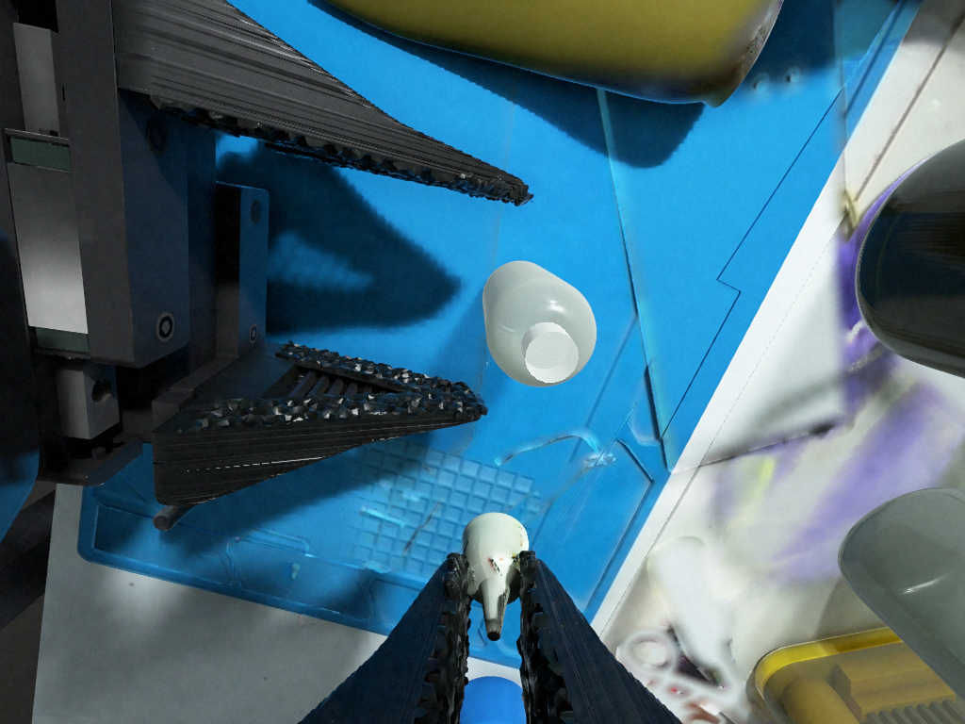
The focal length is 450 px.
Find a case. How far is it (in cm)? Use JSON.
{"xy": [824, 647], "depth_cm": 20.8}
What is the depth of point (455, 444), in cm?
18.1
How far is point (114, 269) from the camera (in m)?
0.083
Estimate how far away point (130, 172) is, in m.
0.080
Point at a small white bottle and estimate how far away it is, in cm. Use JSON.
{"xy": [531, 351], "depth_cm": 9.0}
